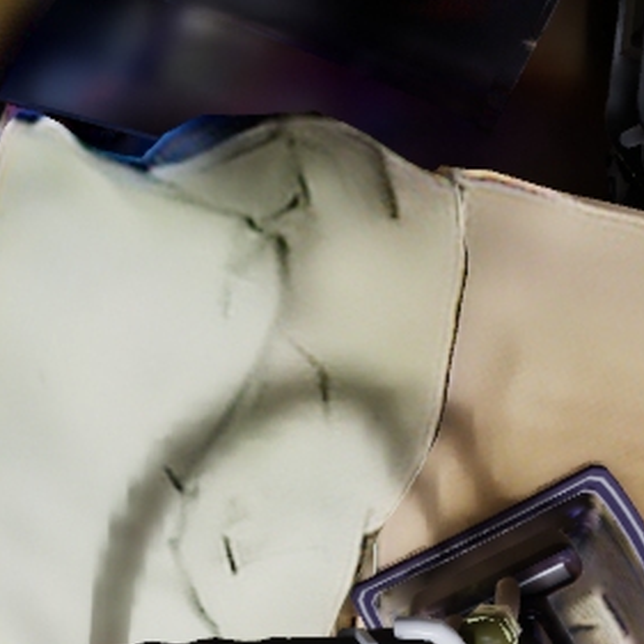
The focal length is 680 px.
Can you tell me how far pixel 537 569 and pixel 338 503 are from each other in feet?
0.298

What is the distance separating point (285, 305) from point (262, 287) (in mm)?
12

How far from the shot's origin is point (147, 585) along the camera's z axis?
12.07 inches

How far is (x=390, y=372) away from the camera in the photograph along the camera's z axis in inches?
11.15

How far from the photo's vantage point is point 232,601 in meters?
0.307

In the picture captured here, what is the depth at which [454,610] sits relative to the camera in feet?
0.883

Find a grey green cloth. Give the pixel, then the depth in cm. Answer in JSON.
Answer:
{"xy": [147, 432], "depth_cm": 29.7}

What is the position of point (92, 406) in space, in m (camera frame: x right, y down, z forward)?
(-0.105, 0.036, 0.297)

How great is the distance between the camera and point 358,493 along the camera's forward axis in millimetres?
290

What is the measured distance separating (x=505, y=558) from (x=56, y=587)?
22.2 centimetres

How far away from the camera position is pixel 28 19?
1.332 feet

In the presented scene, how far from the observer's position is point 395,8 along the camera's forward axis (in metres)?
0.539

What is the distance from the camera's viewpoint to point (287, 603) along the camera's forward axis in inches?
11.91

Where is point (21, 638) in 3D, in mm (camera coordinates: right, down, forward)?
(-169, 161, 317)
